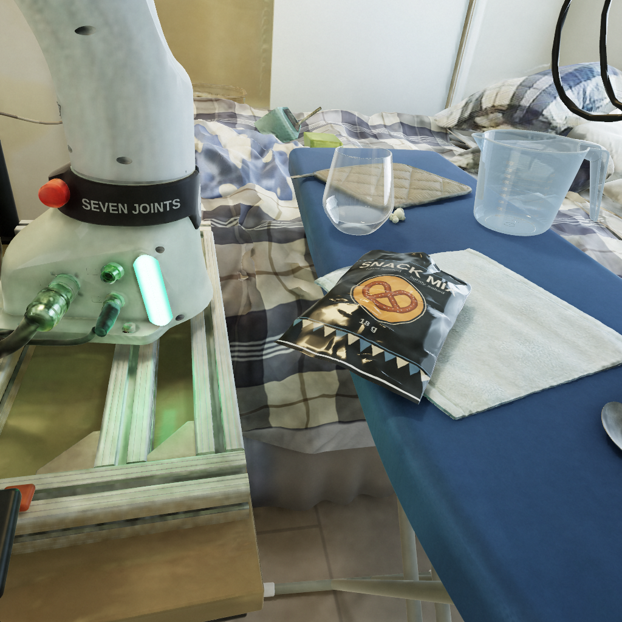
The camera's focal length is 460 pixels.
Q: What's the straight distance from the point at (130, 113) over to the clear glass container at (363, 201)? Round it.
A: 0.29 metres
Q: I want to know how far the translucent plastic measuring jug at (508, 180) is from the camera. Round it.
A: 0.59 metres
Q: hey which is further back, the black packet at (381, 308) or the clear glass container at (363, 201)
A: the clear glass container
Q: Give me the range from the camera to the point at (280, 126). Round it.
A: 1.69 metres
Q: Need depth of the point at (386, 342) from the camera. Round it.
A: 0.37 metres
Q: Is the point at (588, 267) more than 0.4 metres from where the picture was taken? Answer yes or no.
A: yes
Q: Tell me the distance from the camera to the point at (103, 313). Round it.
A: 0.40 metres
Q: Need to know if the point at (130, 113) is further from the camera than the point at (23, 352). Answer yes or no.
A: no
